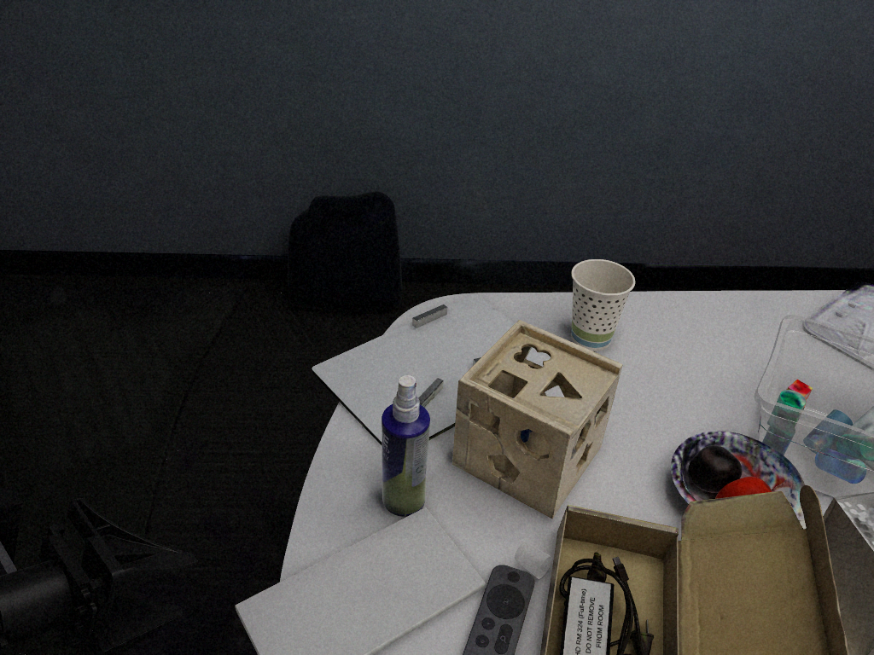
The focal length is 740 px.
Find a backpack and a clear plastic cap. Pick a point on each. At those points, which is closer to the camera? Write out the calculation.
Backpack: pixel (360, 238), depth ≈ 217.5 cm
Clear plastic cap: pixel (532, 558), depth ≈ 78.1 cm
Depths: 78.1 < 217.5
Closer: clear plastic cap
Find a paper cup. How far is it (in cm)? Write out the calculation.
Location: (595, 307)
Edges: (572, 293), (621, 314)
Span in the image = √((621 − 572)² + (314 − 293)²) = 53 px
Actual span ≈ 7.4 cm
Distance = focal length × actual span / span in the image = 740 × 7.4 / 53 = 103.3 cm
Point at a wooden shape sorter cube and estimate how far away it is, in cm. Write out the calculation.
Location: (483, 416)
Edges: (491, 485), (569, 341)
Span in the image = √((569 − 491)² + (485 − 341)²) = 164 px
Actual span ≈ 19.5 cm
Distance = focal length × actual span / span in the image = 740 × 19.5 / 164 = 88.0 cm
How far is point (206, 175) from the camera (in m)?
2.296
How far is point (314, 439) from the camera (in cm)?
197.0
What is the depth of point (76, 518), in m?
0.663
